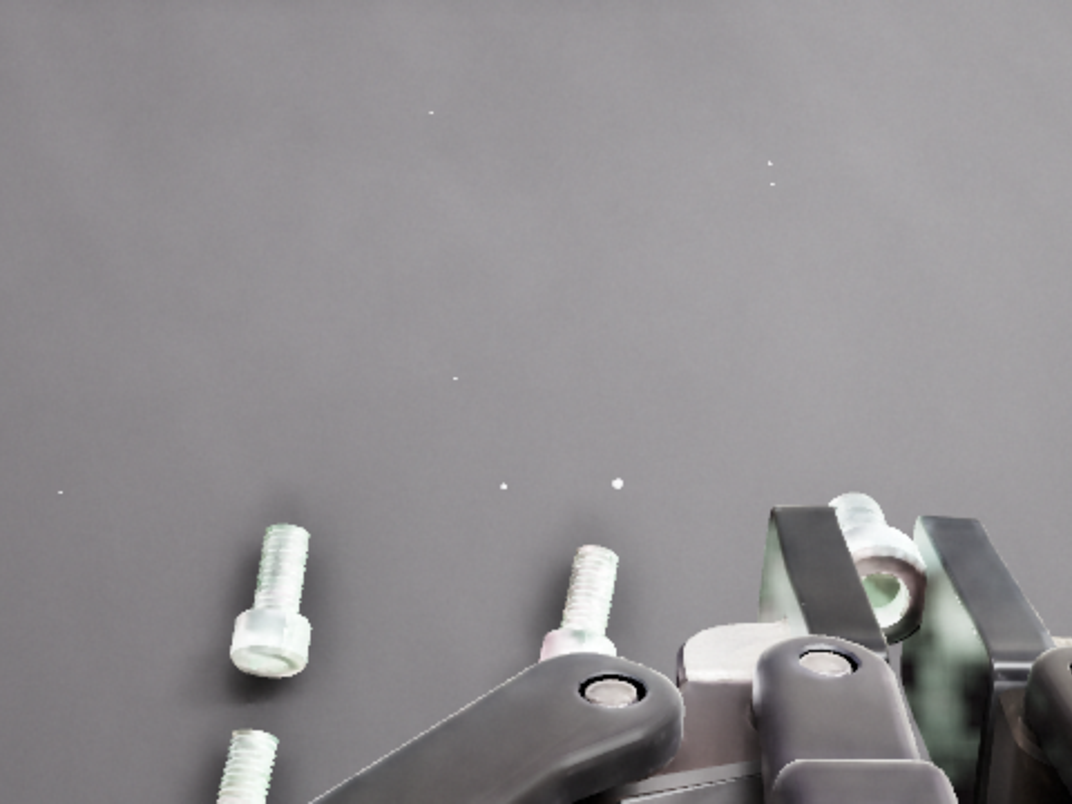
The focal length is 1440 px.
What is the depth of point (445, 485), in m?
0.258
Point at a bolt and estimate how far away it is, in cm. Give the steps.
Pixel: (284, 637)
Endpoints: (265, 676), (290, 525)
Apparent size = sqrt((290 - 265)^2 + (676 - 525)^2) = 153 px
Actual size ≈ 2.6 cm
Distance from the camera = focal length * actual size / apparent size = 1440 * 2.6 / 153 = 24.5 cm
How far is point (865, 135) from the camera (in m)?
0.289
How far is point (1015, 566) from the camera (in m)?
0.256
